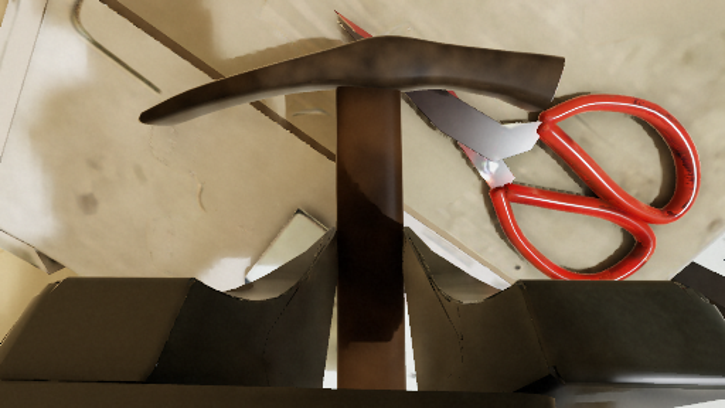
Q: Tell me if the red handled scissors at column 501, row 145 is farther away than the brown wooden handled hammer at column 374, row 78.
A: yes
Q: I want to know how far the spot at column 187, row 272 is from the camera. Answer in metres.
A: 0.233 metres
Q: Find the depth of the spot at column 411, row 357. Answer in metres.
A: 0.231 metres
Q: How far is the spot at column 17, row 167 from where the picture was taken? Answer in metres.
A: 0.219 metres
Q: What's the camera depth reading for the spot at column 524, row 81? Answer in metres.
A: 0.120 metres
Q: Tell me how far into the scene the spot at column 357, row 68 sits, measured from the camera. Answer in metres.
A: 0.120 metres
